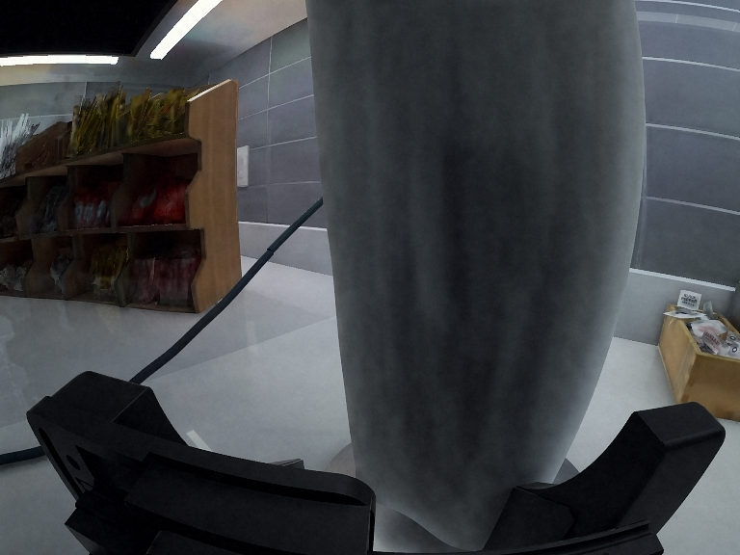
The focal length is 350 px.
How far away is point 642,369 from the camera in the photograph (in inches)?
12.58

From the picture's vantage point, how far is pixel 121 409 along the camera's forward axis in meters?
0.043

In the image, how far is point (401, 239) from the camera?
0.237 feet

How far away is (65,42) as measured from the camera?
1.664 feet

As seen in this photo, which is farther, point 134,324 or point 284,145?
point 284,145

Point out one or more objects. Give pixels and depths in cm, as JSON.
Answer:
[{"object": "power cord", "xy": [195, 329], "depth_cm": 28.8}, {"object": "black panel", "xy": [145, 29], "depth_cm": 57.5}, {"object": "tissue roll", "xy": [493, 105], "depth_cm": 5.6}, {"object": "wooden rack", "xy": [131, 208], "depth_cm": 46.7}]

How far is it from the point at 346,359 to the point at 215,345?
1.135 feet

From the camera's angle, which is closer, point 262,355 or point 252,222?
point 262,355

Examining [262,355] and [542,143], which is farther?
[262,355]

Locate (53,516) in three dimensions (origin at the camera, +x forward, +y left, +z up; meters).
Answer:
(0.118, 0.200, -0.152)

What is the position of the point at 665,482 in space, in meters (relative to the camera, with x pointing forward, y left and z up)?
(0.038, -0.051, -0.035)

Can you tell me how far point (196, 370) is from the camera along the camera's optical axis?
33.4cm

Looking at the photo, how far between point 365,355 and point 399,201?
0.142ft

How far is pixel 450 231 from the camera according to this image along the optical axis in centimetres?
6.7

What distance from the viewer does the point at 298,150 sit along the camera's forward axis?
780 mm

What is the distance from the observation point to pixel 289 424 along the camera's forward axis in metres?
0.261

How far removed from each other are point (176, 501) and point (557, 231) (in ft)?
0.246

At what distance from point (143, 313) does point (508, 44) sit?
0.597 m
